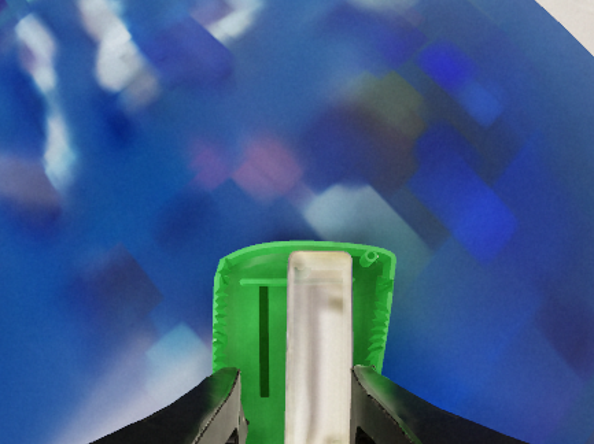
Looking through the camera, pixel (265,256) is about 10.1 cm away.
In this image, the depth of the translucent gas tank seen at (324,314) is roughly 8.8 cm.
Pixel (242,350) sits 9.5 cm from the camera.
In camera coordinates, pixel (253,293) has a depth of 9.9 cm.
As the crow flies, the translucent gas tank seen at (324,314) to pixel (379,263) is 2.2 cm.
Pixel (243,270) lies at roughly 10.0 cm from the camera.
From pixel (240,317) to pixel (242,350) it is 0.8 cm.
